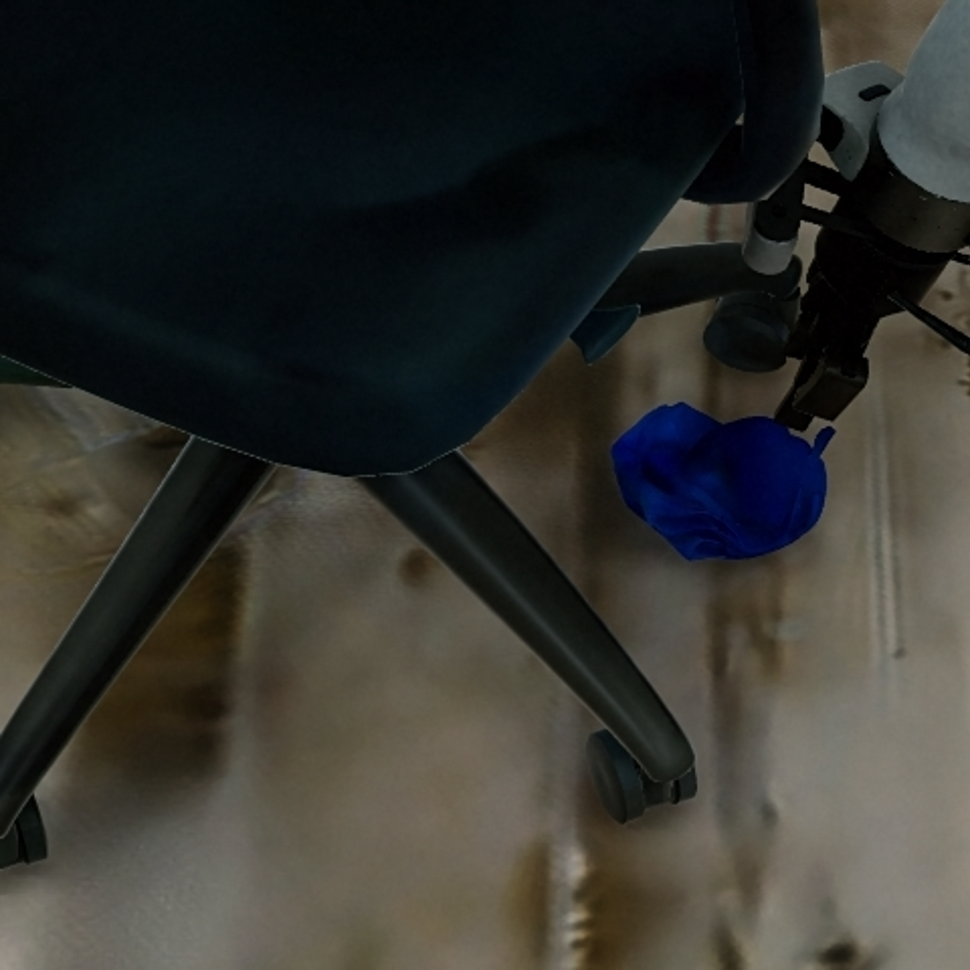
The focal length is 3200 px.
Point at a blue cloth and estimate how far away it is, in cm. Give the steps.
Location: (708, 483)
Edges: (614, 470), (824, 504)
Apparent size = sqrt((824 - 614)^2 + (504 - 470)^2) = 213 px
True size ≈ 13.5 cm
Depth = focal length * true size / apparent size = 3200 * 13.5 / 213 = 202.8 cm
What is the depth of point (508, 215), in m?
1.59
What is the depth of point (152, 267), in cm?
155.3
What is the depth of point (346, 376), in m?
1.52
